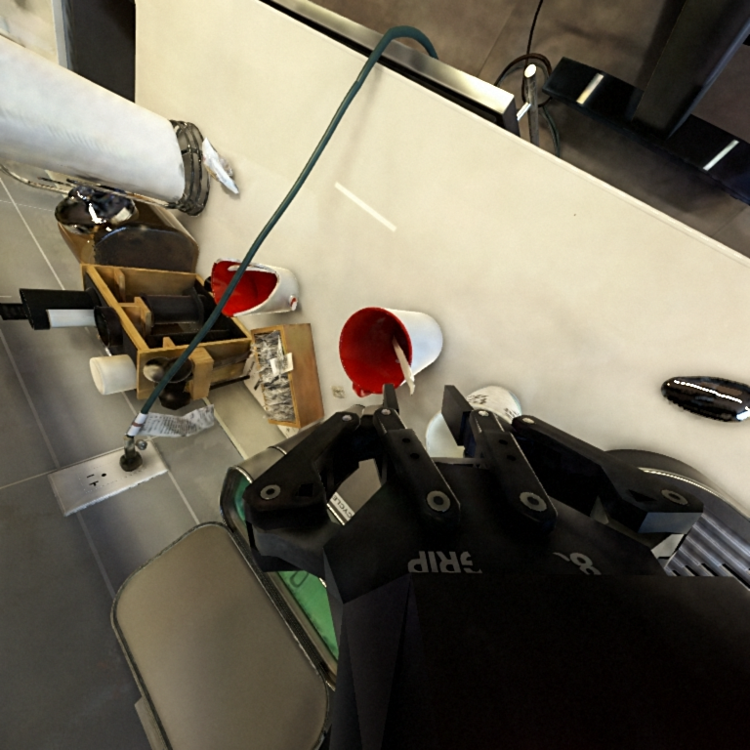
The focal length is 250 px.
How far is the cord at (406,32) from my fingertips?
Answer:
around 44 cm
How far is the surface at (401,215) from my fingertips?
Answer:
around 27 cm
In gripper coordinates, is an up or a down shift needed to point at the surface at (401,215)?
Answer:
up
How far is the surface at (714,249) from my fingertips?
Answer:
around 27 cm
